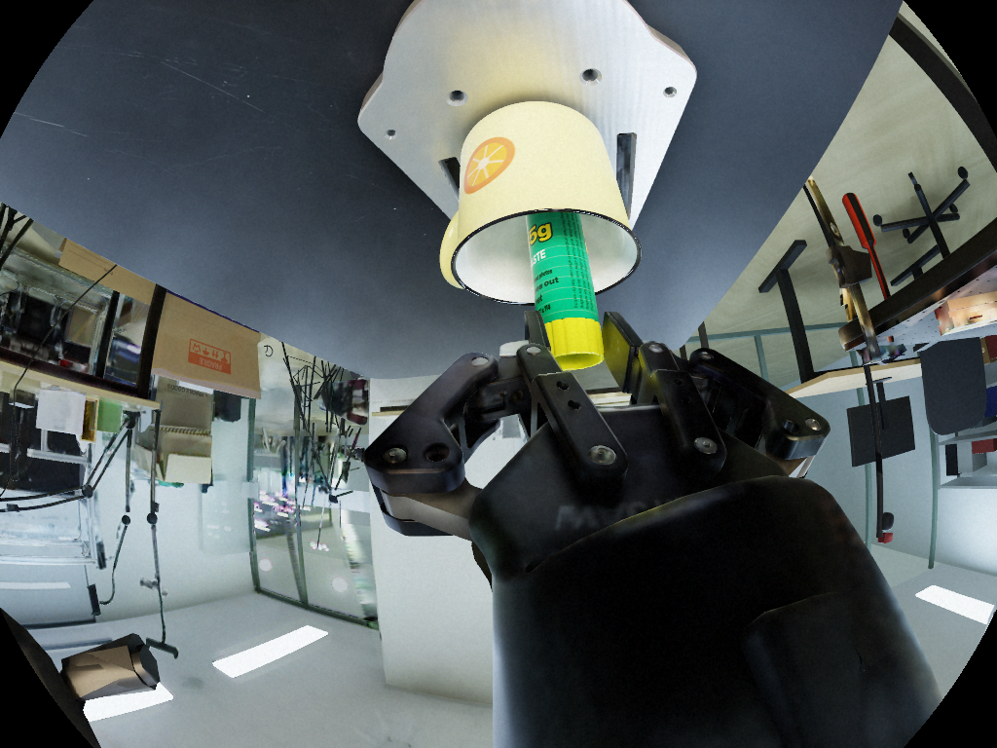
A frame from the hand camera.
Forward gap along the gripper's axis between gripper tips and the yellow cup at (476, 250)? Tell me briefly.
Approx. 55 mm.
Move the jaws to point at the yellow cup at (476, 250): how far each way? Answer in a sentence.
Shift 45 mm to the left and 25 mm up.
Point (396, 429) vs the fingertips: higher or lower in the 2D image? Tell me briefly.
In the 2D image, point (396, 429) appears lower than the fingertips.
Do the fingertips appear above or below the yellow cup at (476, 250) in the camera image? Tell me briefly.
In the camera image, the fingertips are below the yellow cup at (476, 250).
